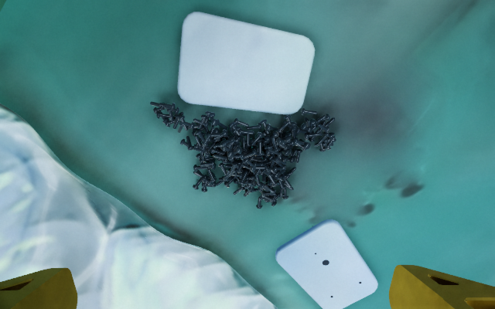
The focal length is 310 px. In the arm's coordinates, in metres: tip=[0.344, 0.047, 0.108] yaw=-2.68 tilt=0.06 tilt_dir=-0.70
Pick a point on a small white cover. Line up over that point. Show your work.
Small white cover: at (209, 42)
Spot straight below the gripper: (241, 159)
Offset right in the image ≈ -0.016 m
Offset up in the image ≈ 0.060 m
Image right, in the arm's axes = (cos(yaw), sin(yaw)) = (cos(-2.68), sin(-2.68)) = (-0.895, -0.445)
Image up, in the arm's axes = (-sin(yaw), cos(yaw)) = (0.445, -0.895)
Move = offset right × image right + offset up × image up = -0.016 × (-0.895, -0.445) + 0.060 × (0.445, -0.895) = (0.041, -0.047) m
New position = tip + move = (0.344, 0.047) + (0.041, -0.047) = (0.385, 0.000) m
Length of the move = √(0.041² + (-0.047)²) = 0.062 m
Lined up already (within 0.02 m)? 0.062 ≥ 0.02, so no
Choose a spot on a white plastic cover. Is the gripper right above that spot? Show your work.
White plastic cover: at (330, 283)
Spot straight below the gripper: (241, 159)
Offset right in the image ≈ 0.062 m
Offset up in the image ≈ -0.097 m
Image right, in the arm's axes = (cos(yaw), sin(yaw)) = (cos(-2.68), sin(-2.68)) = (-0.895, -0.445)
Image up, in the arm's axes = (-sin(yaw), cos(yaw)) = (0.445, -0.895)
Move = offset right × image right + offset up × image up = 0.062 × (-0.895, -0.445) + (-0.097) × (0.445, -0.895) = (-0.099, 0.059) m
New position = tip + move = (0.344, 0.047) + (-0.099, 0.059) = (0.245, 0.106) m
Length of the move = √((-0.099)² + 0.059²) = 0.115 m
Lined up (within 0.02 m)? 0.115 ≥ 0.02, so no
